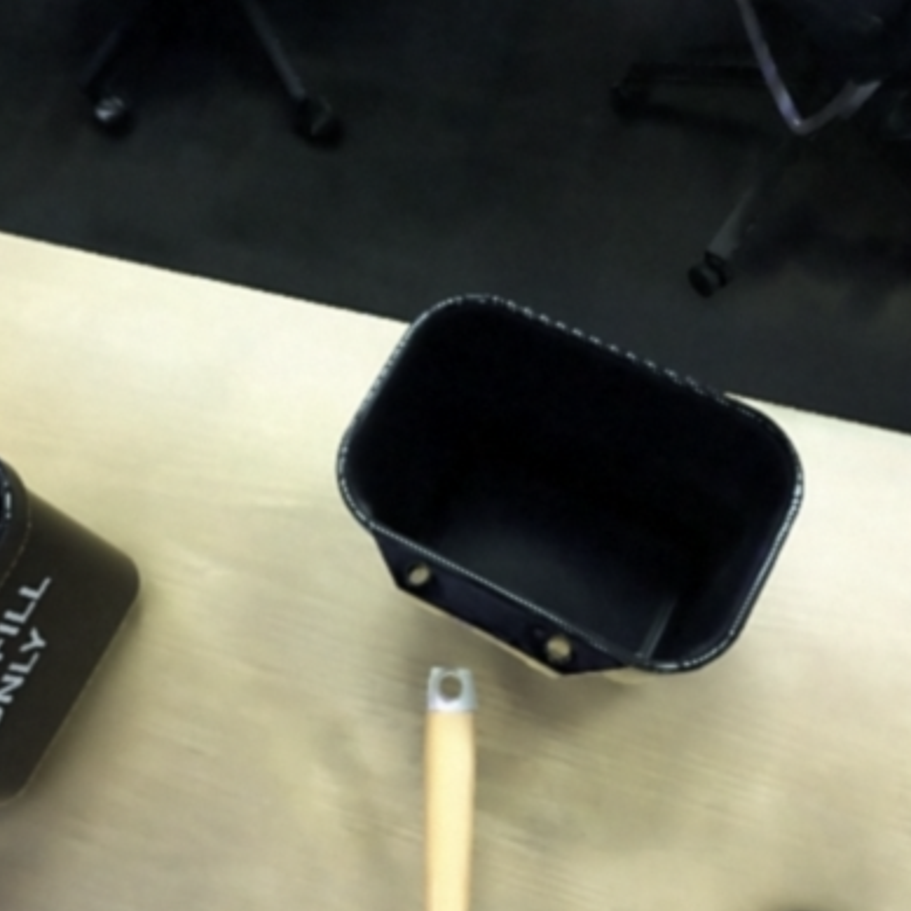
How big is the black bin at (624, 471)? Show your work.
Actual span ~ 19.3 cm
Opposite edges: (361, 407), (760, 591)
Apparent span = sqrt((760 - 361)**2 + (591 - 407)**2) = 439 px
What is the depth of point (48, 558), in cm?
42.7
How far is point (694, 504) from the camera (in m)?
0.482
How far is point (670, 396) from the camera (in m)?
0.392
